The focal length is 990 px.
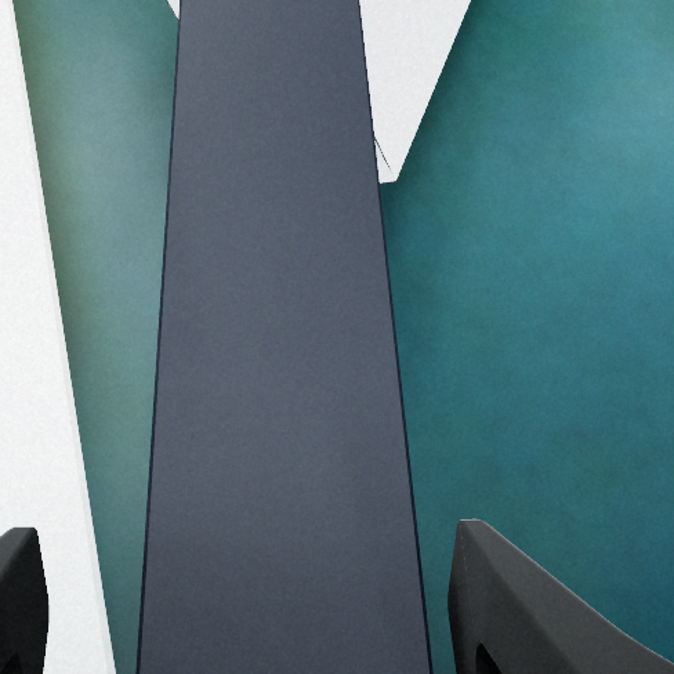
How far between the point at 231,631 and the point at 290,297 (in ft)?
0.16

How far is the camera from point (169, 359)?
13.2 cm

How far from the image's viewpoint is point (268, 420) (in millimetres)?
127

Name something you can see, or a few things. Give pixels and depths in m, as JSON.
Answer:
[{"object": "black box", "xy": [282, 627], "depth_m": 0.110}]

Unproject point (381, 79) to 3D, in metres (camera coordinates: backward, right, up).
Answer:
(-0.254, 0.011, 0.065)

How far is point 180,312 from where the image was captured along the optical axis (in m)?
0.14

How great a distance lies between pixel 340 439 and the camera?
4.95 inches

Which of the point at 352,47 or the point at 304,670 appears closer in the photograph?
the point at 304,670

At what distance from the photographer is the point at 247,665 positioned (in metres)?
0.11

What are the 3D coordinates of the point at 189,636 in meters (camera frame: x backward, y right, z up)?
(-0.108, -0.016, -0.033)

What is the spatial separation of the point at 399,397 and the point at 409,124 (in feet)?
0.49

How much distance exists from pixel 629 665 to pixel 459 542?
0.124ft

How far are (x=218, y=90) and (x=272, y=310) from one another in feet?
0.16

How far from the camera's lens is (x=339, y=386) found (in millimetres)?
131

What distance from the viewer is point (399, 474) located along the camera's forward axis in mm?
123

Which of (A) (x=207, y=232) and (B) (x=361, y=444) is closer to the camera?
(B) (x=361, y=444)

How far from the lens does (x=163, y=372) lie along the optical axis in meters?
0.13

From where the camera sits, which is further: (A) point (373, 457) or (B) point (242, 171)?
(B) point (242, 171)
